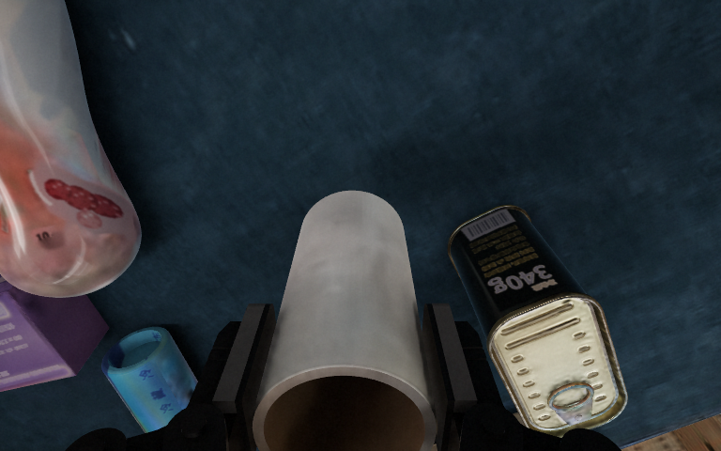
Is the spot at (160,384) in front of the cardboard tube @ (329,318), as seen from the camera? no
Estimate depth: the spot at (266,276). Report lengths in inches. 11.4in
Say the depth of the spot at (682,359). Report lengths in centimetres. 34.0cm
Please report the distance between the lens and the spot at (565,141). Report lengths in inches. 9.9in
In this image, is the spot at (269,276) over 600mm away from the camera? no
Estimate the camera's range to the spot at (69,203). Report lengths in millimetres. 203mm
